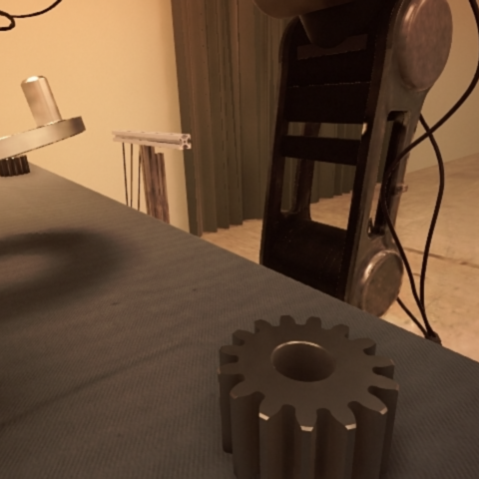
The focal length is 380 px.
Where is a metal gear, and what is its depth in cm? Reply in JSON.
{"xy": [283, 415], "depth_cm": 8.3}
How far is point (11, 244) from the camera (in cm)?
27.2
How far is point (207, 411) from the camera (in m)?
0.115
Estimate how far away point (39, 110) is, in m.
0.212
